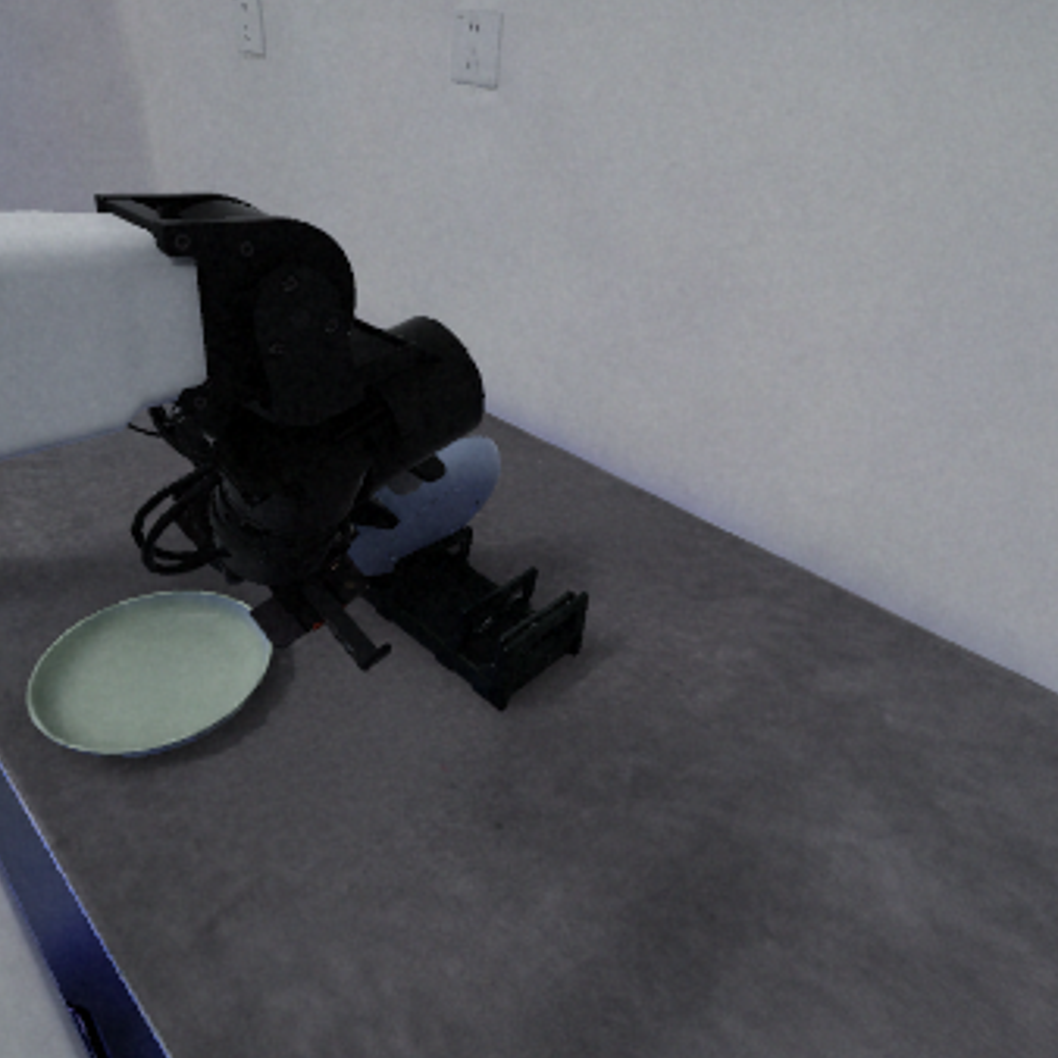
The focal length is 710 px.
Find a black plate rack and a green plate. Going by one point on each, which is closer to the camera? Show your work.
Black plate rack: at (449, 605), depth ≈ 75.6 cm
Green plate: at (164, 690), depth ≈ 63.8 cm
Comparison: 63.8 < 75.6
Closer to the camera: green plate
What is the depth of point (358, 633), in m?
0.370
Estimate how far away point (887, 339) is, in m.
0.735
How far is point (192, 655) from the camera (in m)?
0.675
